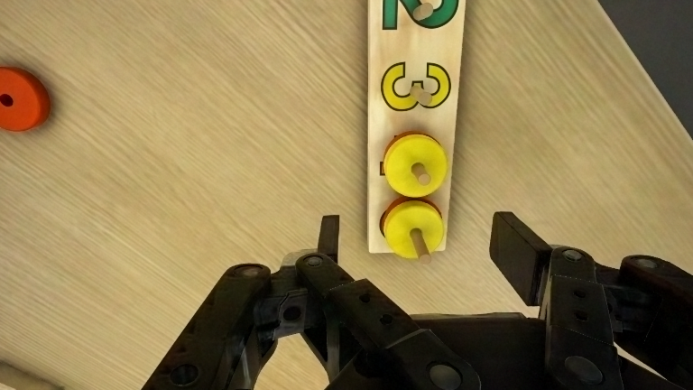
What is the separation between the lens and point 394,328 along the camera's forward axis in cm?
8.3

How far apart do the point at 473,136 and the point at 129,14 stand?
0.724 ft

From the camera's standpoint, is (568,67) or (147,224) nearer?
(568,67)

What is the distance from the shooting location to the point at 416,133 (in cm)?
22.8

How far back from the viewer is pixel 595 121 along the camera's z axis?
0.252 meters

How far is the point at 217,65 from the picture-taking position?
0.232m

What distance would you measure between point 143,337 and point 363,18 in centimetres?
28.3

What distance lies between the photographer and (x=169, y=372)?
77 millimetres

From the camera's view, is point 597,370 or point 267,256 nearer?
point 597,370

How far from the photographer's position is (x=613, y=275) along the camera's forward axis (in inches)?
4.62

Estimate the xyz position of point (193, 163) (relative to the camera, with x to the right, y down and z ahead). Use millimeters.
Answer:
(-101, -21, 253)

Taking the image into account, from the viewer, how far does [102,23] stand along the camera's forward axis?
0.730ft

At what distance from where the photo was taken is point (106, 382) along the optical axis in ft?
1.033

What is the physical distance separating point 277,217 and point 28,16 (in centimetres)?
18.5

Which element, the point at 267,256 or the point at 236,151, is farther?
the point at 267,256

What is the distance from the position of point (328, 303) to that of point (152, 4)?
0.212 meters

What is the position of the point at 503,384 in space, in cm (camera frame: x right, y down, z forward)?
(3.1, 3.7, 7.6)

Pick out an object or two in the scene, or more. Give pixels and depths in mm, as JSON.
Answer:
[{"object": "yellow ring", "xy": [428, 146], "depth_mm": 219}]
